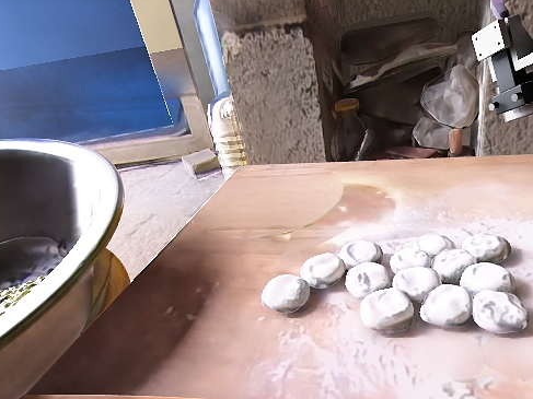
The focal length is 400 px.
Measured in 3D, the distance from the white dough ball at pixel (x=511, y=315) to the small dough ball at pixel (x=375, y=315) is 3.1 in.
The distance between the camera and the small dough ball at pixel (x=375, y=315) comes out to 9.9 in.
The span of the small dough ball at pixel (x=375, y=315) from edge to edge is 1.3 in.
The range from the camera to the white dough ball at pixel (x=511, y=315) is 9.4 in.
